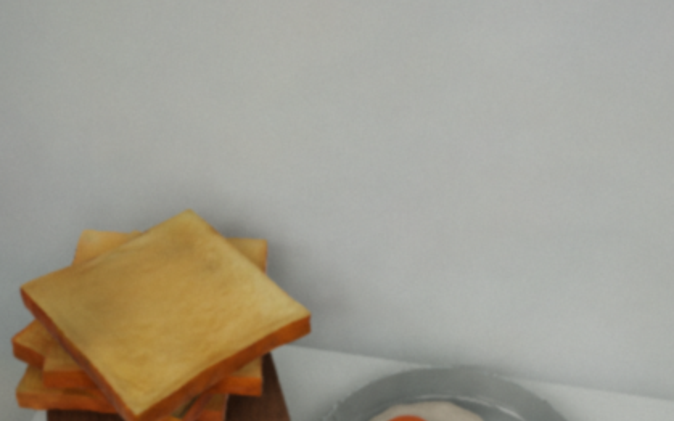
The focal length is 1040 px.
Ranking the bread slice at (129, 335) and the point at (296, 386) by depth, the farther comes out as the point at (296, 386).
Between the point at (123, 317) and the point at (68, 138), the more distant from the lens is the point at (68, 138).
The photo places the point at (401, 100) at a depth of 23.3 in.
